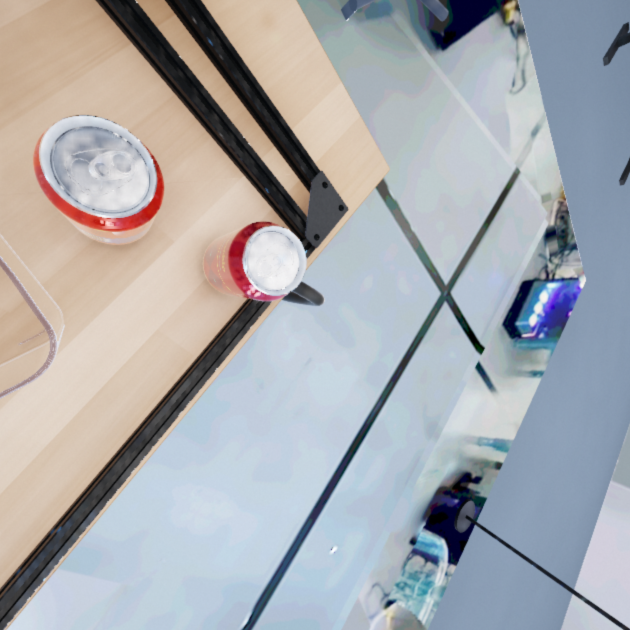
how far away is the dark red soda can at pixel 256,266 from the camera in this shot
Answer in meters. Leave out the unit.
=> 0.227
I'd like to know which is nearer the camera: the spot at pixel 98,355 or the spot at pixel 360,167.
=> spot at pixel 98,355
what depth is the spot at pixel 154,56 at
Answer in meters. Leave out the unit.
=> 0.260
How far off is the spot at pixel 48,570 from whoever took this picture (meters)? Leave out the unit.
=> 0.257
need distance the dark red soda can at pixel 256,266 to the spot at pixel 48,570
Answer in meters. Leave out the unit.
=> 0.324
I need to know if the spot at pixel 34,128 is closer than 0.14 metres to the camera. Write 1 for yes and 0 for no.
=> 0
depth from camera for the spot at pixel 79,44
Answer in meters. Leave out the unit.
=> 0.247
